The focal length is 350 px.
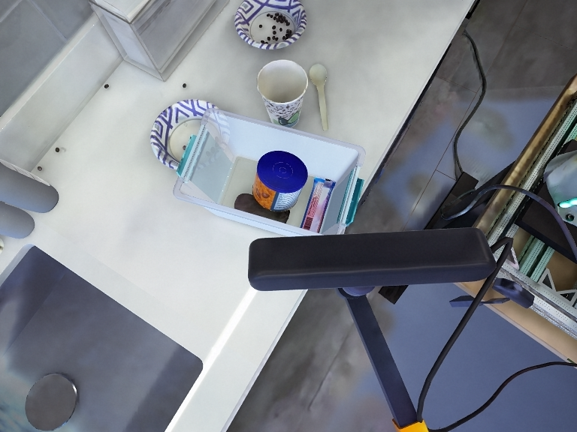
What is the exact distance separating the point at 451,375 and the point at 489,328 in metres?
0.25

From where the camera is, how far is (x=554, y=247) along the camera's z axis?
688mm

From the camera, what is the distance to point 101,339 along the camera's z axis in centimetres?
76.3

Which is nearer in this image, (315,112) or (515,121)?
(315,112)

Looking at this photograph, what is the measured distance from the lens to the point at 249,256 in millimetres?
251

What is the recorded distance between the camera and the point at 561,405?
1.32 m

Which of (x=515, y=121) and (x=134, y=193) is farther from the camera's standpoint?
(x=515, y=121)

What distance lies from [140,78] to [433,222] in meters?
1.15

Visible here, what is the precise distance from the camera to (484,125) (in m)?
1.63

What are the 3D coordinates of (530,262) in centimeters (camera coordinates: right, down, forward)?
(48.2, 9.2, 68.8)

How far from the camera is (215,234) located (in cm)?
64.4

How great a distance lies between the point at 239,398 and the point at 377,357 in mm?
341

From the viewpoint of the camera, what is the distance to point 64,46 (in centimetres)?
63.6

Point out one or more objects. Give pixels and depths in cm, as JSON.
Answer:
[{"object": "patterned paper bowl", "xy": [254, 18], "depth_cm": 76.1}, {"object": "wrapped bar", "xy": [318, 202], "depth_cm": 63.2}, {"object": "paper cup", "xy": [276, 88], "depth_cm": 66.5}, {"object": "clear holder", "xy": [161, 55], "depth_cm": 68.4}, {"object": "grey bottle", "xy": [13, 177], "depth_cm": 56.3}]

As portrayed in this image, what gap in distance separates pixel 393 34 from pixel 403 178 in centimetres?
90.3

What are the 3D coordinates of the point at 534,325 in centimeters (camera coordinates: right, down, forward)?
(49.2, 22.0, 69.2)

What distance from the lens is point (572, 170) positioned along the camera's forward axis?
0.65 m

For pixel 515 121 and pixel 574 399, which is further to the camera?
pixel 515 121
